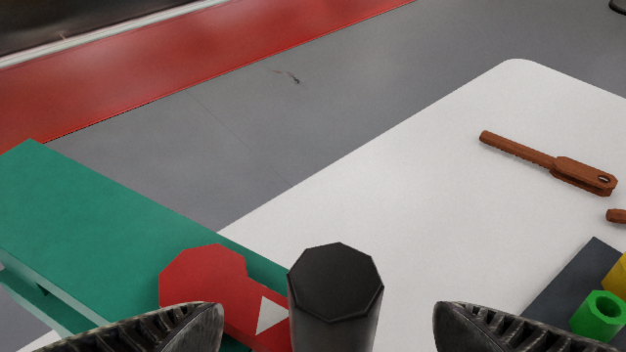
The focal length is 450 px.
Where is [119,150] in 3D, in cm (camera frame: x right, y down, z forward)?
(-80.0, -10.7, 185.1)

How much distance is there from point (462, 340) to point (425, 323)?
0.363 meters

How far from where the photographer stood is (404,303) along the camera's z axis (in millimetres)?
433

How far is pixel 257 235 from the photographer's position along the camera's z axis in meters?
0.495

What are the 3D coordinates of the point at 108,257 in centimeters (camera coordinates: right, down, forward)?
(-6.4, 2.5, 13.9)

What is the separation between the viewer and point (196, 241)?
14.4cm

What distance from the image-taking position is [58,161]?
17.2 cm

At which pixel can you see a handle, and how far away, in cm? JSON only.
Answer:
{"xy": [586, 179], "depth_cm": 53.7}

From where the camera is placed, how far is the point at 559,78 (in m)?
0.736

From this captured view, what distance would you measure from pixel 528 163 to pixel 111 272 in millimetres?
564

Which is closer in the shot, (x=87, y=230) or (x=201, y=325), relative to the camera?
(x=201, y=325)

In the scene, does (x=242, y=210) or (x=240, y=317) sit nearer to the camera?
(x=240, y=317)

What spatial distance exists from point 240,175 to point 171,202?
0.273 meters

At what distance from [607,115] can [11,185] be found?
2.438 feet

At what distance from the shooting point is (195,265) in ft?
0.415

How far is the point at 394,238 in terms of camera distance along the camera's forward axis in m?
0.492

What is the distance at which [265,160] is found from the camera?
179.3 centimetres

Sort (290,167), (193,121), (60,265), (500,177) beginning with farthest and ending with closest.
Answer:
(193,121)
(290,167)
(500,177)
(60,265)
